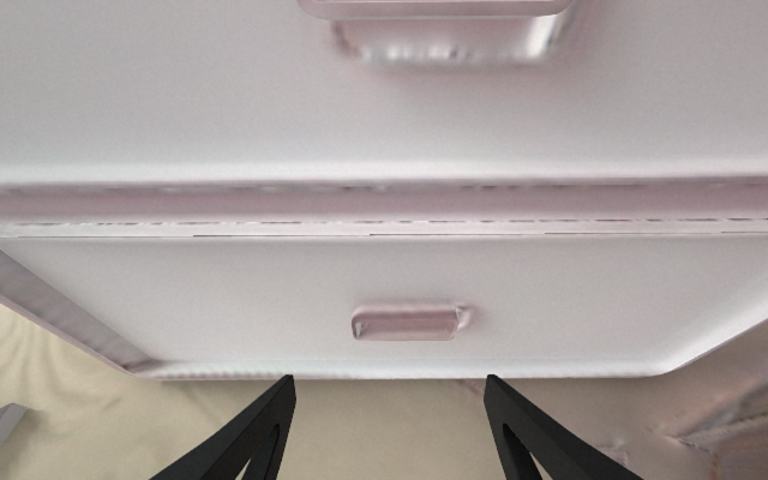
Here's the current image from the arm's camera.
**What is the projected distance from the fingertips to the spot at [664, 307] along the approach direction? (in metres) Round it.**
Approx. 0.03 m

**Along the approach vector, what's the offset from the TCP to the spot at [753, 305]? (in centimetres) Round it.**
Approx. 2 cm

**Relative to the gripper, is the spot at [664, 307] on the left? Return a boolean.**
False

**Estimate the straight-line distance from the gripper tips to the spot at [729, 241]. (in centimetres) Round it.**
Approx. 14 cm

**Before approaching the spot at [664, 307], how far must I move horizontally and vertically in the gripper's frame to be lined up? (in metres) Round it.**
Right 0.13 m / up 0.02 m

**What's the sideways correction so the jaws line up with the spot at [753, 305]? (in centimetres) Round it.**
Right 16 cm

